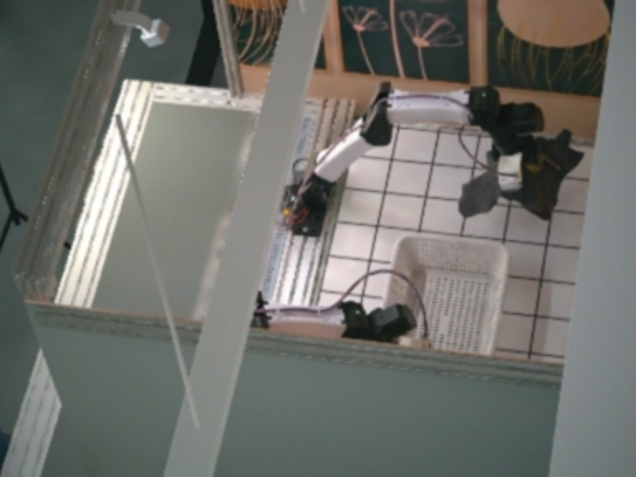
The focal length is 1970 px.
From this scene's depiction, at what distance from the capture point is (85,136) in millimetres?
3639

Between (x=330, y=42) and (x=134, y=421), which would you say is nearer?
(x=134, y=421)

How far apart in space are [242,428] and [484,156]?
129.7 cm

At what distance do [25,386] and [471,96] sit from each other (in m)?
1.734

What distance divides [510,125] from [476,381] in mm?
1054

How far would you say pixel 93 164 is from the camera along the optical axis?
584.3 cm

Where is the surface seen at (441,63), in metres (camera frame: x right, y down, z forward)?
(0.295, -0.418, 4.724)

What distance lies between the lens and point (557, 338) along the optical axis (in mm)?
4456

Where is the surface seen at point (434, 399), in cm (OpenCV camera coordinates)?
(20.8, 28.7, 350.9)

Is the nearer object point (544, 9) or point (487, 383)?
point (487, 383)

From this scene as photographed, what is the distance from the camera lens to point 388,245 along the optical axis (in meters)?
4.640

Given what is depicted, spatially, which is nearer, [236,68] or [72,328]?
[72,328]

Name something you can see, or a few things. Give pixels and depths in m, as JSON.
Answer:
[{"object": "white plastic basket", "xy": [494, 313], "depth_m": 4.414}]

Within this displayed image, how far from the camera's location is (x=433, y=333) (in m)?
4.482

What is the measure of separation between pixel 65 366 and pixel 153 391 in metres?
0.170

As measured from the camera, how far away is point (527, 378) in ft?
10.923

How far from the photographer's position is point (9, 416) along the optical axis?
17.602ft

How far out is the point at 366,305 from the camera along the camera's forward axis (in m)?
4.548
